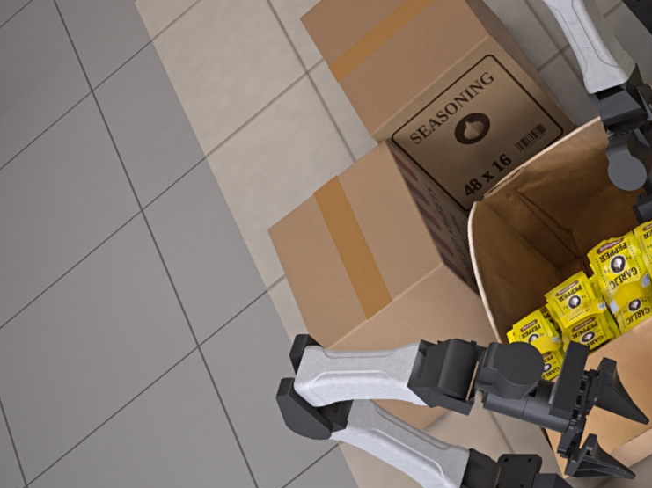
* **the surface at (173, 121) ↔ the surface at (78, 14) distance:** 1.7 ft
* **sensor-to-surface at (177, 395) distance:** 13.8 ft
* **lens-to-surface at (543, 73) distance:** 13.5 ft
* **the surface at (168, 272) z-depth:** 14.5 ft
